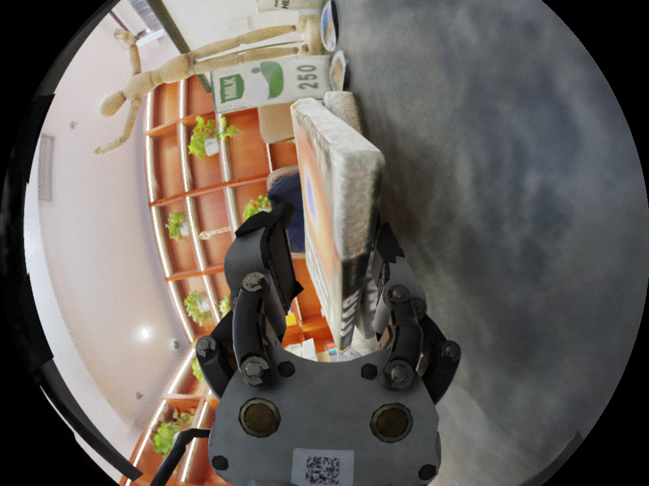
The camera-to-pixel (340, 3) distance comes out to 119 mm.
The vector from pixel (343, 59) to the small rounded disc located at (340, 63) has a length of 14 mm.
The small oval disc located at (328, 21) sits 153 mm from the camera.
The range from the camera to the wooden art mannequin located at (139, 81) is 169 mm.
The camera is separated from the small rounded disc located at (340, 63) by 164 mm.
